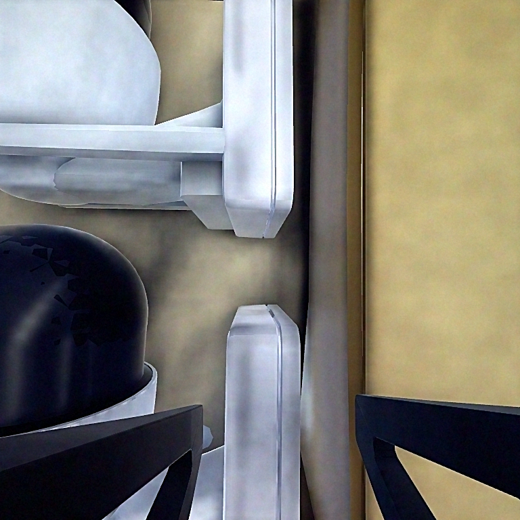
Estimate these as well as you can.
- What would it take, sideways and vertically, for the arm to point at the spot at (356, 496)?
- right 3.2 cm and down 4.0 cm
- So is the spot at (313, 64) left of the fingers, or right of them?
- right
- Please estimate the fingertips' distance from the spot at (221, 362).
- 12.6 cm
- Approach-axis distance from fingertips to the spot at (356, 496), please.
- 2.1 cm
- How far forward until the jaws are level with the spot at (313, 64)?
- 11.3 cm
